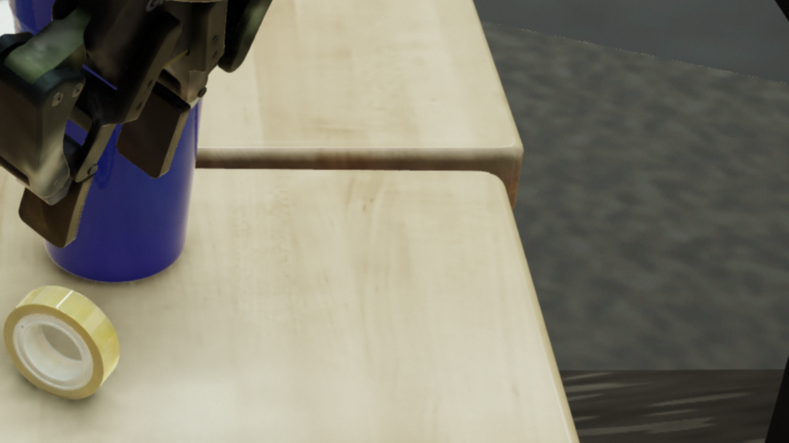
What is the distance between the camera and the small tape roll seen at <99, 364> (cm)? Just the number.
=> 66.0
What width must the gripper clear to close on the small tape roll seen at <99, 364> (cm)? Just the number.
=> 4.5
